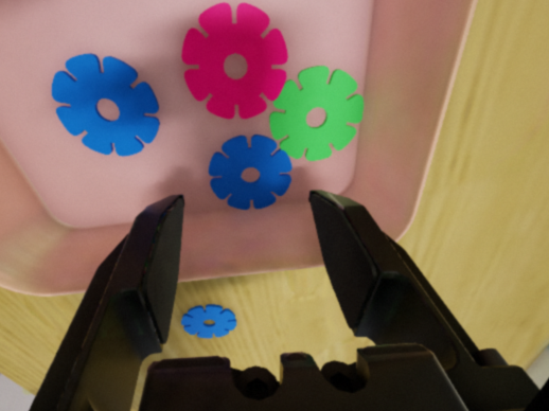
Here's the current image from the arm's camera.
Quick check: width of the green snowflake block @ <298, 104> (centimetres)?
4.0 cm
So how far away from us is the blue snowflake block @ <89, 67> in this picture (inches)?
4.0 in
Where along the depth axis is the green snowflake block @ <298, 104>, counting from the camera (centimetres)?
11.3 cm
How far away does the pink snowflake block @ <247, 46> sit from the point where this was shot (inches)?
4.0 in
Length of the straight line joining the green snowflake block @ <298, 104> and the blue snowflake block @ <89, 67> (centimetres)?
8.4 cm
